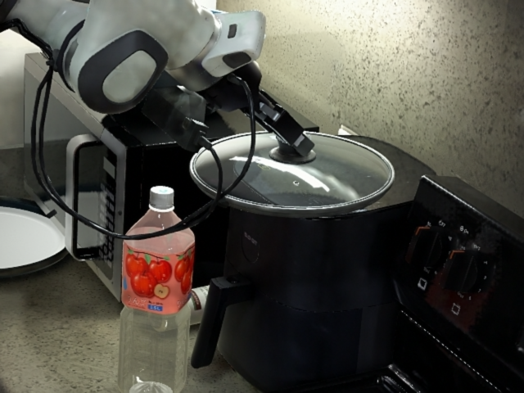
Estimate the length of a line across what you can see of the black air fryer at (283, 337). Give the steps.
Real span ≈ 22.2 cm
Endpoints: (203, 308), (356, 364)
Apparent span = √((356 − 203)² + (364 − 308)²) = 163 px
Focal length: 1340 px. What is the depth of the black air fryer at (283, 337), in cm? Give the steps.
Distance from the camera = focal length × real span ÷ apparent span = 1340 × 22.2 ÷ 163 = 182.5 cm
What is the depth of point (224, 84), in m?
1.606
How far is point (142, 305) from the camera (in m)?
1.766
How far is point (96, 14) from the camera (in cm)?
152.0
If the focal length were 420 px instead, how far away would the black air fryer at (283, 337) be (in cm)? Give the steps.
Distance from the camera = focal length × real span ÷ apparent span = 420 × 22.2 ÷ 163 = 57.2 cm
